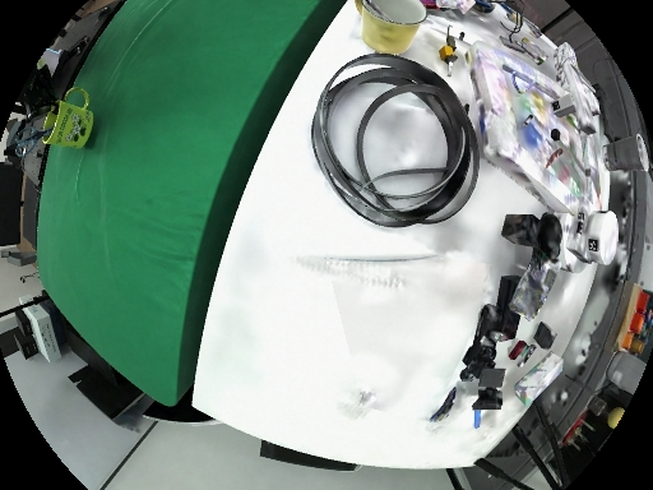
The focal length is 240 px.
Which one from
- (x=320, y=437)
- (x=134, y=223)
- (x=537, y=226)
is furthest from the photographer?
(x=320, y=437)

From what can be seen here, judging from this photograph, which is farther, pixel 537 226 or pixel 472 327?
pixel 472 327

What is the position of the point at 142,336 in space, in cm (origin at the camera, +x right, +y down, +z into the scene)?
(-35.4, 17.5, 33.1)

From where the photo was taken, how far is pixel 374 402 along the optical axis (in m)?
0.353

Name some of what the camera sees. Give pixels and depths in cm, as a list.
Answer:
- black strap (452, 146): 28.4 cm
- yellow cup (83, 135): 24.8 cm
- black coiled band (426, 211): 28.0 cm

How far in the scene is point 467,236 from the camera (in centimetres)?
31.6

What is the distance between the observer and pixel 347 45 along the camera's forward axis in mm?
285

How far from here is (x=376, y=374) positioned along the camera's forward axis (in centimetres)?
34.4

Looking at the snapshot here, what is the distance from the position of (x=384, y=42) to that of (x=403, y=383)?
0.548 m

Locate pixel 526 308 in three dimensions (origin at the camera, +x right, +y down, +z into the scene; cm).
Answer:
(31.1, 9.8, 26.5)

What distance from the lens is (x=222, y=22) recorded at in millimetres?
257

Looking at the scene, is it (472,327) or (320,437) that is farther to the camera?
(320,437)

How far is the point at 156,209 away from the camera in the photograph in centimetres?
30.1

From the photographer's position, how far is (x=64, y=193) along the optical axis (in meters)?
0.306

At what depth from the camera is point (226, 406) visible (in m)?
0.369

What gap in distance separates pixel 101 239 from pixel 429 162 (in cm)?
59.9

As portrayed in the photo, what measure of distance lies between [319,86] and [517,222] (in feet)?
1.185

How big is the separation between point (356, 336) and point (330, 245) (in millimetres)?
143
